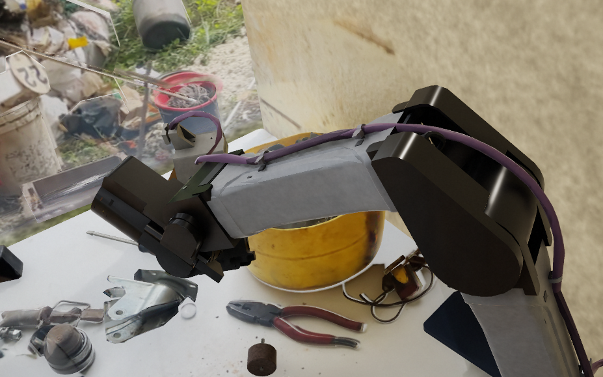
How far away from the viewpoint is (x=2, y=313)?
93.1 cm

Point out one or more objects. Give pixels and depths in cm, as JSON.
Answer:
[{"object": "large metal bracket", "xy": [164, 299], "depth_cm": 84.6}, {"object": "brown domed cap", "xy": [65, 353], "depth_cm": 82.9}, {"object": "red handled pliers", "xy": [261, 315], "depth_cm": 87.8}, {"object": "latch", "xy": [34, 318], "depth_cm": 91.8}, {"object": "dark cord", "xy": [366, 303], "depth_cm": 88.6}, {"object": "brown cylinder", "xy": [267, 363], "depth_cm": 79.8}]

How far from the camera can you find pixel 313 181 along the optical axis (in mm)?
475

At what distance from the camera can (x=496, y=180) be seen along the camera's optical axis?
0.437 metres

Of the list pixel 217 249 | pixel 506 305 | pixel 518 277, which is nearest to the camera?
pixel 518 277

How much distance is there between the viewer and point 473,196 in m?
0.408

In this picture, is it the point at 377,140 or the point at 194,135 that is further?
the point at 194,135

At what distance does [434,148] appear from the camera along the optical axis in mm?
414

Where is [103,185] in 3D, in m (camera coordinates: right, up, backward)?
(-0.189, 0.002, -0.612)

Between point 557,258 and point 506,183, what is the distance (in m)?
0.073

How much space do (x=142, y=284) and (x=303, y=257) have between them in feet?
0.716

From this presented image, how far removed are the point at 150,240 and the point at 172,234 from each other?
68mm

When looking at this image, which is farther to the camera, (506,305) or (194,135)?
(194,135)

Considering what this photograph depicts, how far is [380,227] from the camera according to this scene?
3.018ft

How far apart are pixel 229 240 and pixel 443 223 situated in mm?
206

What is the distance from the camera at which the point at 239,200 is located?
52.1cm

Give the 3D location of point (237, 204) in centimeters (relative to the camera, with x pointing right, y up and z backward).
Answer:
(-5.3, -1.3, -52.4)

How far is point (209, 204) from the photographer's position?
535mm
